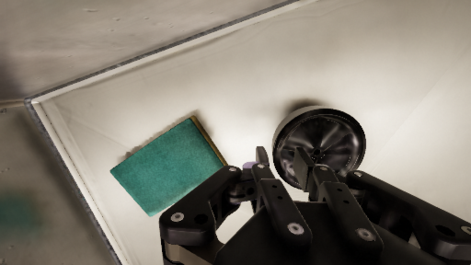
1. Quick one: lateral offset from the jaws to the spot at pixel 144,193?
14.6cm left
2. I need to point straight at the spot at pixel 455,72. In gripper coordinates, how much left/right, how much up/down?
16.7cm right and 7.1cm up
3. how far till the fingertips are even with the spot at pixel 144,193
around 3.1cm
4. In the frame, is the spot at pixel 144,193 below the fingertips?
yes
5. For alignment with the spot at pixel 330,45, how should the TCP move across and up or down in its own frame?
5.0cm right and 9.5cm up
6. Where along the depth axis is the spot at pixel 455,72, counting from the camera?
around 18.1cm
